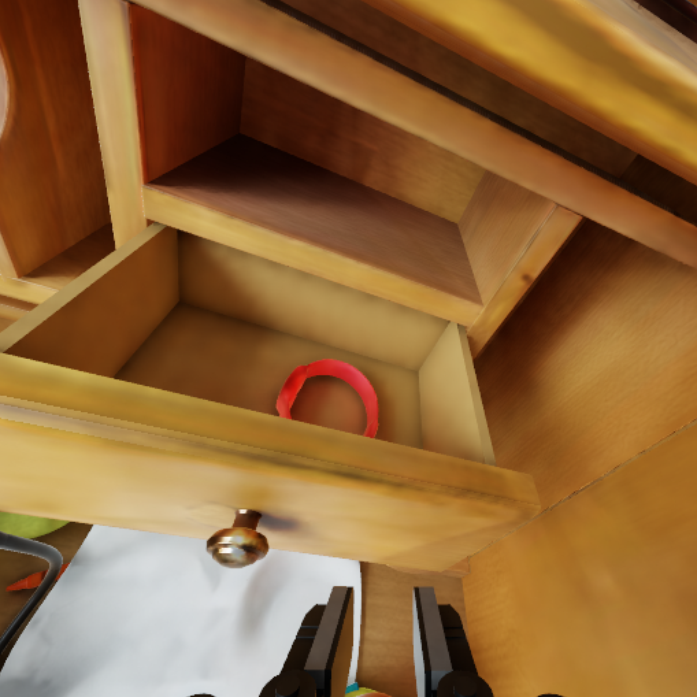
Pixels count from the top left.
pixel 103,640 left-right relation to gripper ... Left.
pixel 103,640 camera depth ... 213 millimeters.
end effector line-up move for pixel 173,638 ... 143 millimeters to the left; 88 millimeters down.
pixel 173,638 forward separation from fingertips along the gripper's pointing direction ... 127 millimeters.
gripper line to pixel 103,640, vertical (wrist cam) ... 81 millimeters down.
